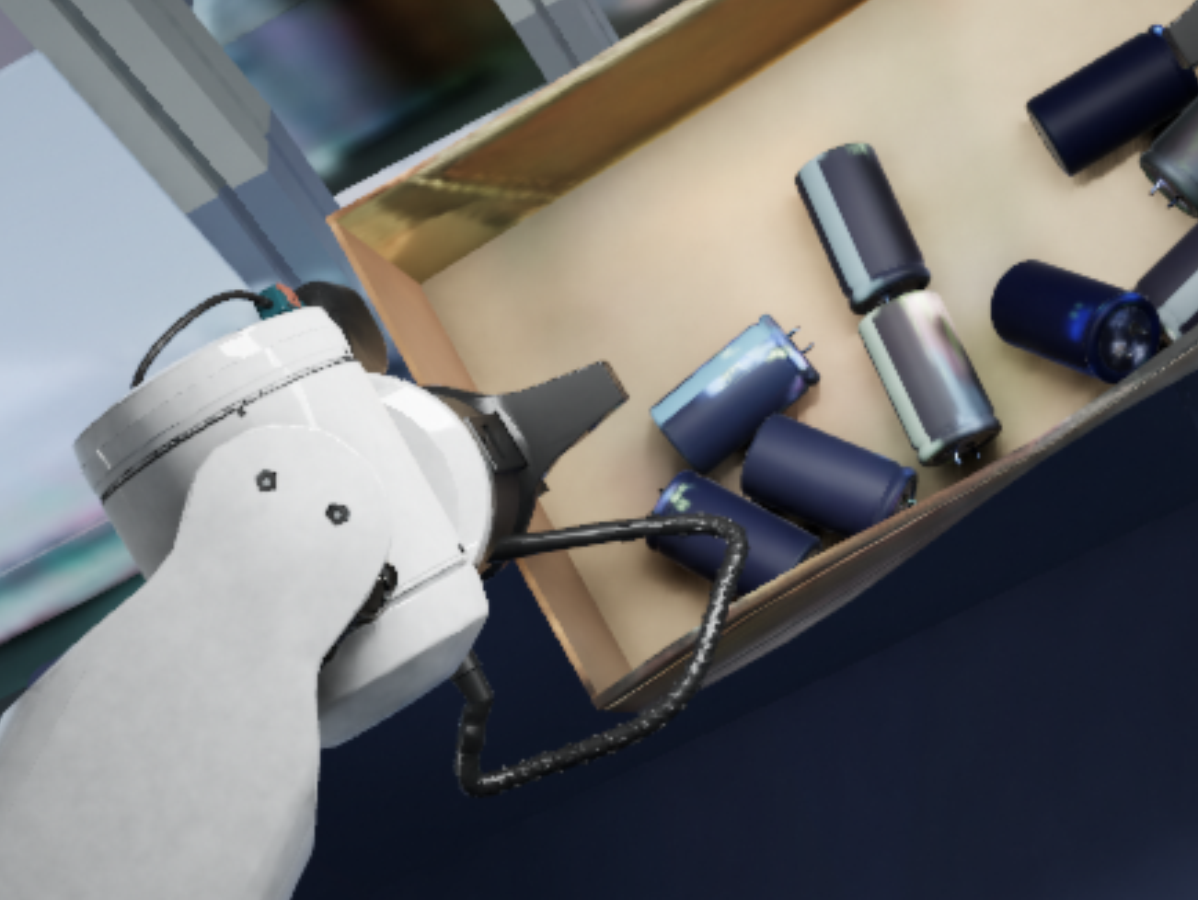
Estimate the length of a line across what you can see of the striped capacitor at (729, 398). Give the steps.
True span ≈ 6.2 cm
Edges: (673, 445), (795, 345)
Apparent span = √((795 - 673)² + (445 - 345)²) = 158 px
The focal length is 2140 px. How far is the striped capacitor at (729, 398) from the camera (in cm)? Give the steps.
Depth = focal length · true span / apparent span = 2140 · 6.2 / 158 = 84.0 cm
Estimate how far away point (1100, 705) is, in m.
1.163
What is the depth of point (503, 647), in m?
1.151
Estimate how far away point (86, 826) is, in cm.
49.4
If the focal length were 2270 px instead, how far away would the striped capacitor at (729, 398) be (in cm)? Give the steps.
Depth = focal length · true span / apparent span = 2270 · 6.2 / 158 = 89.1 cm
